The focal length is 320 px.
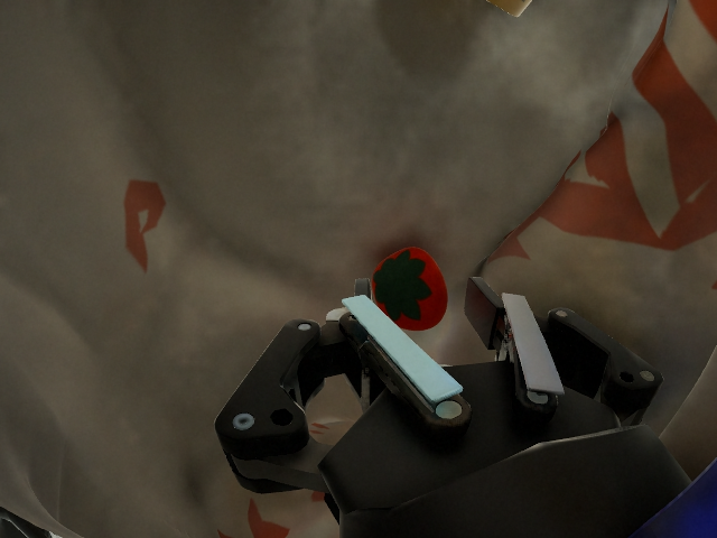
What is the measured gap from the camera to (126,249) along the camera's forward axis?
0.367ft

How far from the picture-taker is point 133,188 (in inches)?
4.54

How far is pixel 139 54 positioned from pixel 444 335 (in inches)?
9.31

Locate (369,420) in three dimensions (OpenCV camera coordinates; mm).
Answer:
(3, 38, 75)

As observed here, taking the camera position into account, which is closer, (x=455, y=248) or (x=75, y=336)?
(x=75, y=336)

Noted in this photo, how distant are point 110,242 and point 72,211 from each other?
2.4cm

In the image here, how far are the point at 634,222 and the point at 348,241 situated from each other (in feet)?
0.498

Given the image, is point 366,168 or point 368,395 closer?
point 368,395

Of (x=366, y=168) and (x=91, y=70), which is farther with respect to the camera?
(x=366, y=168)

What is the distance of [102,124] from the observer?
3.50 inches

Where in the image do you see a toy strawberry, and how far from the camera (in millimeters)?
(398, 296), 167 millimeters

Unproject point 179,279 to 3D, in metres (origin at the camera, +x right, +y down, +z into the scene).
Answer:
(-0.090, 0.005, 0.146)

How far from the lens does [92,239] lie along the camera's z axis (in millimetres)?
94

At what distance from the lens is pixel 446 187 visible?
6.06 inches

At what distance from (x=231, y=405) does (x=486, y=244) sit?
0.545 feet

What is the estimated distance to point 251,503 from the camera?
128 mm

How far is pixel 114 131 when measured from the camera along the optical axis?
3.79 inches

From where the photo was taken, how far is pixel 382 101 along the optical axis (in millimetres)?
120
